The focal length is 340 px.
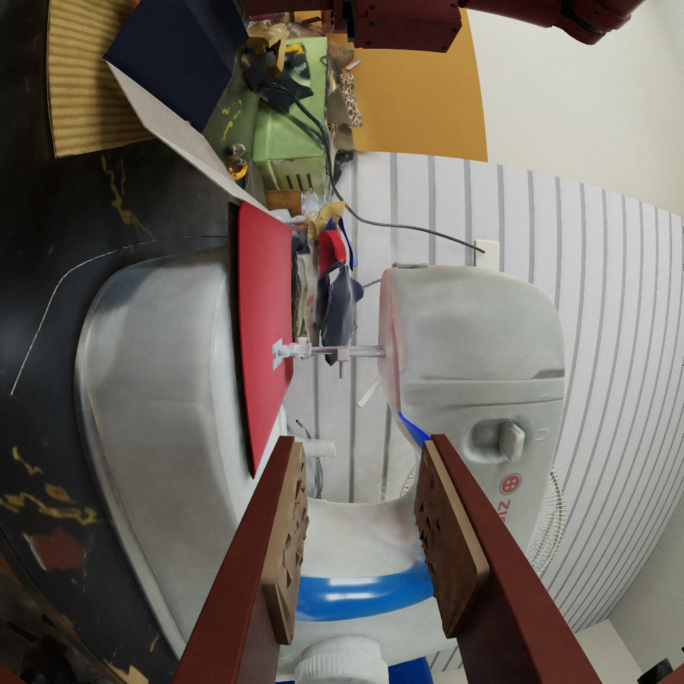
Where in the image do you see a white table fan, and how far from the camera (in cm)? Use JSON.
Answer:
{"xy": [551, 552], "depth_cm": 53.4}

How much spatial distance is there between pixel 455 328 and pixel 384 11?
217 millimetres

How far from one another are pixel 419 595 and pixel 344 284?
13.97 inches

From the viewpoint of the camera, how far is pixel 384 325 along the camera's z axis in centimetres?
23.4

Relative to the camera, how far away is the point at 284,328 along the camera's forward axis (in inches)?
10.11

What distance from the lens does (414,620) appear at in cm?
20.0

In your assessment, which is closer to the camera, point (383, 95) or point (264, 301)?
point (264, 301)

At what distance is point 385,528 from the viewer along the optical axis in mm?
262

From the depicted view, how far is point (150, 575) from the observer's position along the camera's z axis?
0.16 m

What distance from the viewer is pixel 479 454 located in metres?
0.18

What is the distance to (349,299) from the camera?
46.2 cm

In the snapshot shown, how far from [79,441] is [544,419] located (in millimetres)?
266

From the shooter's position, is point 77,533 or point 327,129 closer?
point 77,533

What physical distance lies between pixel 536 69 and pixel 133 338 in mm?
1231

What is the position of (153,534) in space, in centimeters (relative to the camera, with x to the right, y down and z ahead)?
(-10.8, 11.1, 15.2)

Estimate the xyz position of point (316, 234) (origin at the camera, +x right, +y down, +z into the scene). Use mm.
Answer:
(-32, -135, 407)

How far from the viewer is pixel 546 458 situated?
184 millimetres
